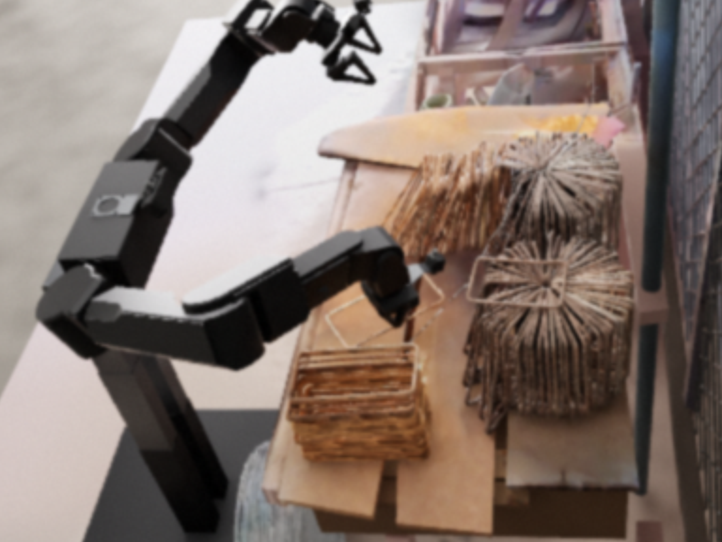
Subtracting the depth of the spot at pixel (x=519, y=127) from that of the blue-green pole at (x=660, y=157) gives -0.3 m.
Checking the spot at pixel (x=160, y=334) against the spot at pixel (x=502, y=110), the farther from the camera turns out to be the spot at pixel (x=502, y=110).
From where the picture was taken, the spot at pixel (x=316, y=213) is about 3.5 m away.
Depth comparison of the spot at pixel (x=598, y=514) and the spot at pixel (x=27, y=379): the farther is the spot at pixel (x=27, y=379).
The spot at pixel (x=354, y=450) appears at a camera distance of 1.5 m.
